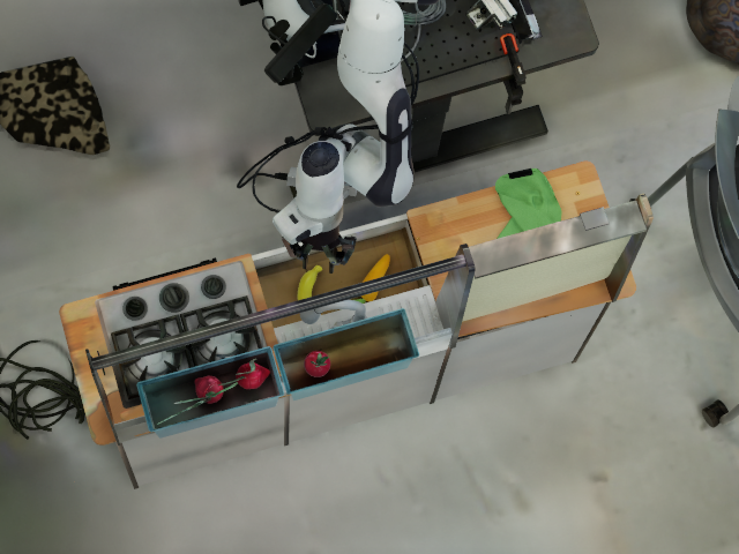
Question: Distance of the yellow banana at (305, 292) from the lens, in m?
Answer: 4.24 meters.

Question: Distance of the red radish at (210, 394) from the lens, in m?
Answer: 3.92 meters.

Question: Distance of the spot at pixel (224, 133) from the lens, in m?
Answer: 4.87 meters.

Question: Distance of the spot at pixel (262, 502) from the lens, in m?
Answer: 4.64 meters.

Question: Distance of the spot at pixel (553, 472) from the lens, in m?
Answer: 4.69 meters.

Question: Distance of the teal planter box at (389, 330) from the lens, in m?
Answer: 4.06 meters.

